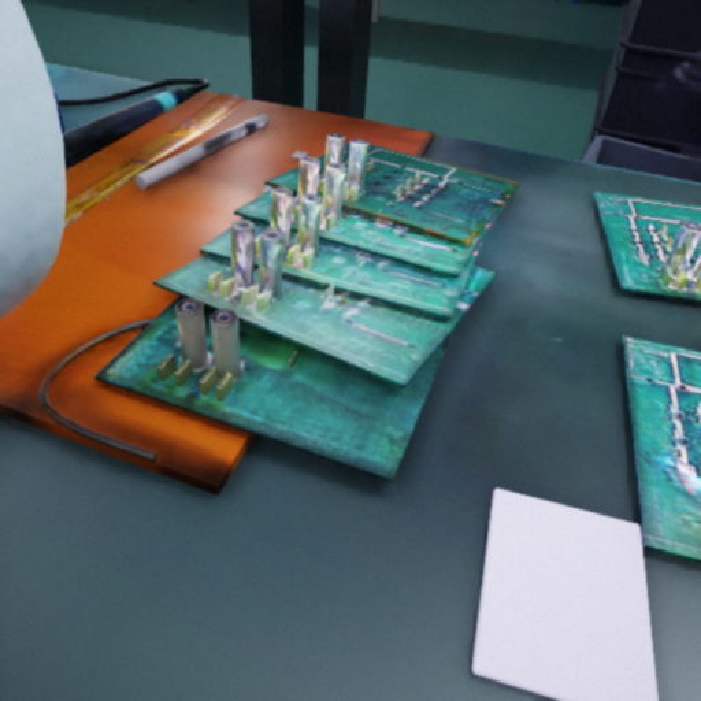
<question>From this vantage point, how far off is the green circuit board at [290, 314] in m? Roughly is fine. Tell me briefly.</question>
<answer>Close to 0.27 metres.</answer>
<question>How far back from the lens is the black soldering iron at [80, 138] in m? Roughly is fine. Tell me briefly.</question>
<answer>Roughly 0.42 metres.</answer>
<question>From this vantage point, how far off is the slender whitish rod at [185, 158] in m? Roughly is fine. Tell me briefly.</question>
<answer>Around 0.40 metres.</answer>
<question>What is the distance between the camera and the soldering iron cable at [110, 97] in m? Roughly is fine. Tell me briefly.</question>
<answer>It's roughly 0.52 metres from the lens.</answer>
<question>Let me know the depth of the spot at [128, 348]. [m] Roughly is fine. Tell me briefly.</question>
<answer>I'd estimate 0.26 metres.</answer>
